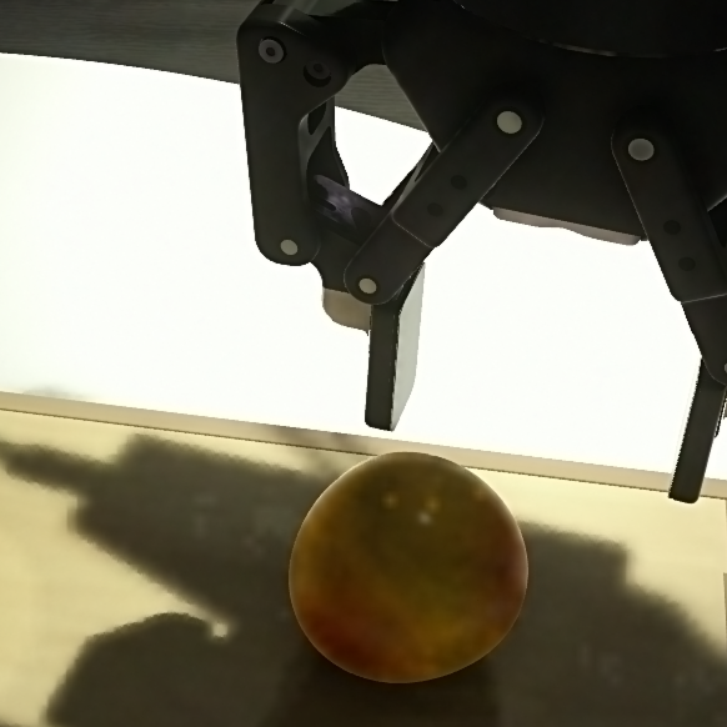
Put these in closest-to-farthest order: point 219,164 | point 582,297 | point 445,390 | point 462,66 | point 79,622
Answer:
point 462,66 → point 79,622 → point 445,390 → point 582,297 → point 219,164

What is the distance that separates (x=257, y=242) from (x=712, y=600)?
17.6 cm

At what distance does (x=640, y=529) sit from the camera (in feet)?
1.491

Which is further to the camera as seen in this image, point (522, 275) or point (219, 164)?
point (219, 164)

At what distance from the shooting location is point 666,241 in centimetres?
30.8

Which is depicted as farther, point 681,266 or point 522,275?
point 522,275

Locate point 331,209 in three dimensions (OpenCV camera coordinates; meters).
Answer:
(-0.007, -0.034, 0.346)

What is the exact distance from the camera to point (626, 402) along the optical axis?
1.903 ft

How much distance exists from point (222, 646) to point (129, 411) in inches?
3.88

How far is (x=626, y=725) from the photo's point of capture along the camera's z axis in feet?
1.310

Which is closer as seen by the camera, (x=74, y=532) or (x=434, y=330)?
(x=74, y=532)

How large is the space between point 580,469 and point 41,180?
0.310m

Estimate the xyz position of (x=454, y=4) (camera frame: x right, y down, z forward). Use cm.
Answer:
(1.7, -6.8, 29.7)

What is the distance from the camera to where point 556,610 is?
1.406 ft

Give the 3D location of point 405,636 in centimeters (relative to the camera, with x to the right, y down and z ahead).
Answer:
(1.0, 6.4, 36.9)

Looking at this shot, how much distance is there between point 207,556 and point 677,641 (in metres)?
0.130

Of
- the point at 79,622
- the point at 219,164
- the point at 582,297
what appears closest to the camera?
the point at 79,622

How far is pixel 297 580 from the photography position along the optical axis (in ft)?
1.259

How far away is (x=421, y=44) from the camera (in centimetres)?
30.5

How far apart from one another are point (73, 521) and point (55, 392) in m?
0.132

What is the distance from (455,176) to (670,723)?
16.7 centimetres

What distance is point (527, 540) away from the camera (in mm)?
449

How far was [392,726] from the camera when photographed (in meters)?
0.395
